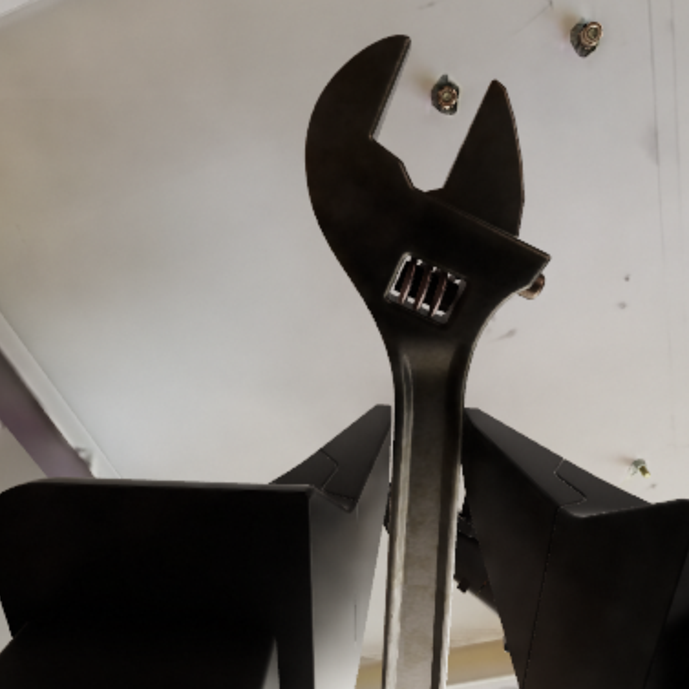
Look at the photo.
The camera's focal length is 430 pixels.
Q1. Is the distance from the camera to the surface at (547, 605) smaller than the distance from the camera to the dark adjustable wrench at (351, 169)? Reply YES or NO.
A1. YES.

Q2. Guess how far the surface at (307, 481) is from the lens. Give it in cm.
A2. 6.4 cm.

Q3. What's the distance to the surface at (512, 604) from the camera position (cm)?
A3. 7.0 cm.

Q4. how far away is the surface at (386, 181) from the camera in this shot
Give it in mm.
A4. 82 mm.

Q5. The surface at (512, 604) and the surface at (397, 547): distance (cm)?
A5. 4.6 cm.

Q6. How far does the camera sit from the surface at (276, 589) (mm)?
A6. 40 mm.

